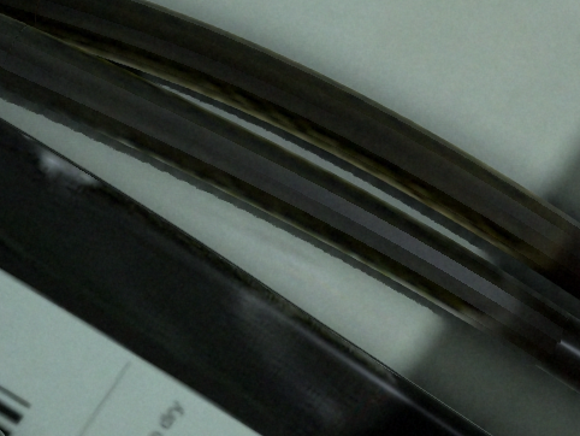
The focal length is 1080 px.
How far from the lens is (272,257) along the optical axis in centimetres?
16.6

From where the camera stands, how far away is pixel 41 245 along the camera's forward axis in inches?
6.49

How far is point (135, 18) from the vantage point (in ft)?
0.49

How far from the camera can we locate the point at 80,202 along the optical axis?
0.16m

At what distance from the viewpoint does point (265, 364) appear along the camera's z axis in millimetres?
166

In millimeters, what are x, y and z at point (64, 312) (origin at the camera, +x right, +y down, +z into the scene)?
(-34, 14, 167)

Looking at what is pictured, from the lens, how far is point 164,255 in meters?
0.16

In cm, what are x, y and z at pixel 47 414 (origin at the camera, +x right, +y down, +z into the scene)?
(-3.7, 3.0, 17.1)

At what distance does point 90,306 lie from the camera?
167 mm

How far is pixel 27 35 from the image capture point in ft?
0.48

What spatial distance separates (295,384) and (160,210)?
0.03m

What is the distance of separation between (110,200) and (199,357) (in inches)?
1.08

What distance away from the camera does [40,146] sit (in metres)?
0.16

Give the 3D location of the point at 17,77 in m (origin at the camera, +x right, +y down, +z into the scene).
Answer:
(-0.035, -0.018, 0.146)
